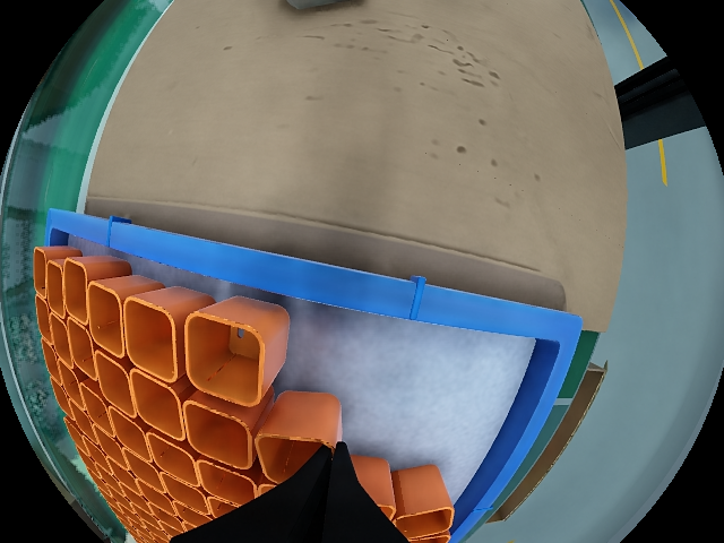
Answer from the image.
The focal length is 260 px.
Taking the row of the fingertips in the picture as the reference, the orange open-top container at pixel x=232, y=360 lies above it.
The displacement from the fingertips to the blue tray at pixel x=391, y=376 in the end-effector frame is 1.0 inches to the right, 0.9 inches up and 1.1 inches forward.
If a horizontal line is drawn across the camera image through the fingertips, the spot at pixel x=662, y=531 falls below it.
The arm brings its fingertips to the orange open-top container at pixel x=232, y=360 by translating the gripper 1.9 inches to the left, 1.2 inches up and 0.7 inches forward.
